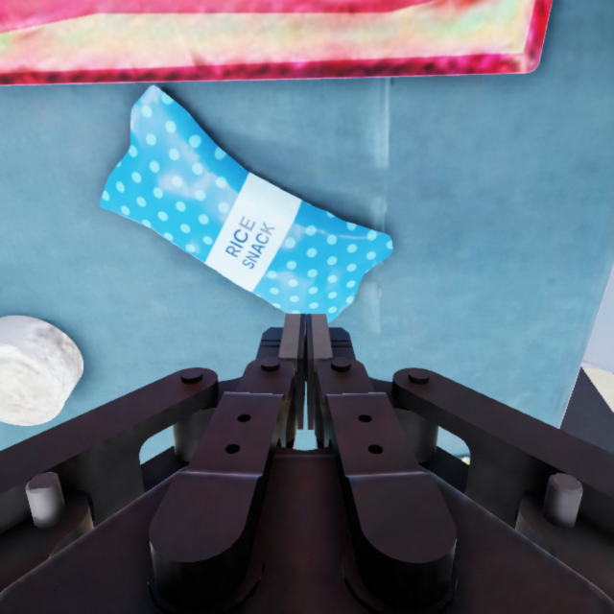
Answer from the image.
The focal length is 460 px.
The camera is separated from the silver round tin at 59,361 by 25 centimeters.
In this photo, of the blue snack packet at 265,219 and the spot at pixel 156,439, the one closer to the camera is the blue snack packet at 265,219.
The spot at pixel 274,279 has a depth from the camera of 22 centimeters.
